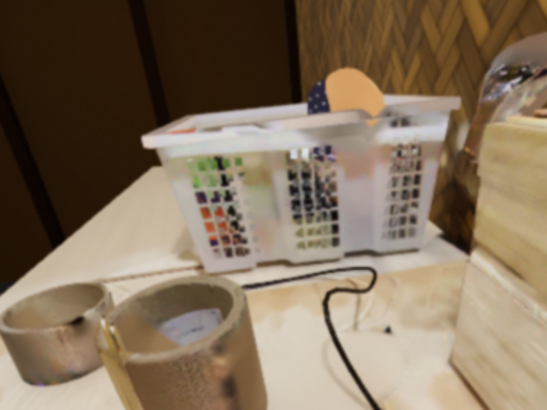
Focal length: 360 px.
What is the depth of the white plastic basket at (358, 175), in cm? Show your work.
True size ≈ 33.3 cm
Edge pixels: (169, 183), (441, 152)
Size in pixels = √((441 - 169)² + (183 - 152)²) = 274 px
Depth = focal length × true size / size in pixels = 360 × 33.3 / 274 = 43.8 cm
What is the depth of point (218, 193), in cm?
42.6
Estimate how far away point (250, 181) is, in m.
0.426
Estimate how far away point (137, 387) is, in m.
0.201
